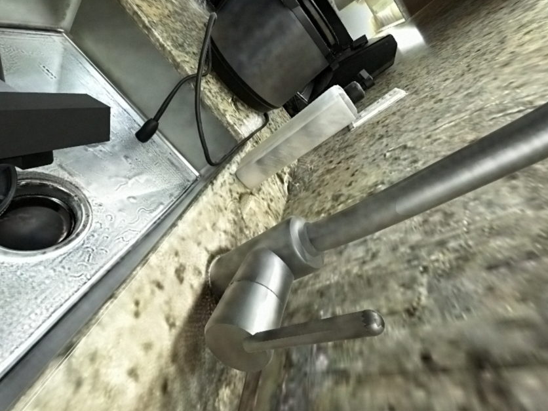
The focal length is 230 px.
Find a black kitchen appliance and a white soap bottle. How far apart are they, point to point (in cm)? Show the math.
Black kitchen appliance: at (273, 19), depth ≈ 38.0 cm
White soap bottle: at (301, 134), depth ≈ 28.3 cm
Difference in the image plane ≈ 21.6 cm
Depth difference = 38.0 - 28.3 = 9.7 cm
Distance = √(difference in the image plane² + depth difference²) = √(21.6² + 9.7²) = 23.7 cm
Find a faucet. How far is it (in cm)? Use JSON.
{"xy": [254, 307], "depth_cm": 13.4}
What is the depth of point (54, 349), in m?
0.16
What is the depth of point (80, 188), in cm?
32.5
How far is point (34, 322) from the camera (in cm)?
22.5
